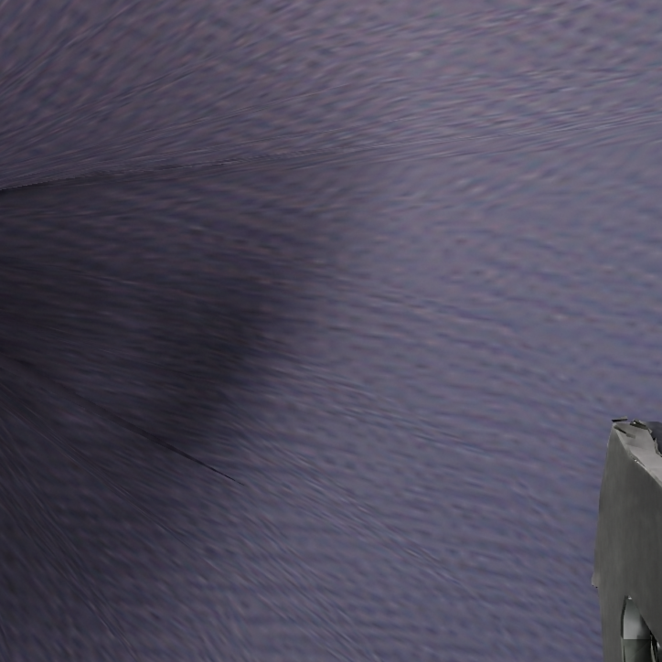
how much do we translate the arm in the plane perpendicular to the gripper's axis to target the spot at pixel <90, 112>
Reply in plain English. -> 3.2 cm left and 1.0 cm up, then it's aligned.
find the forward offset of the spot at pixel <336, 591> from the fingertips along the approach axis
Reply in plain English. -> The spot at pixel <336, 591>: 4.2 cm.
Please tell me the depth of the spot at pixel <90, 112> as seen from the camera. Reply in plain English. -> 13.2 cm or so.
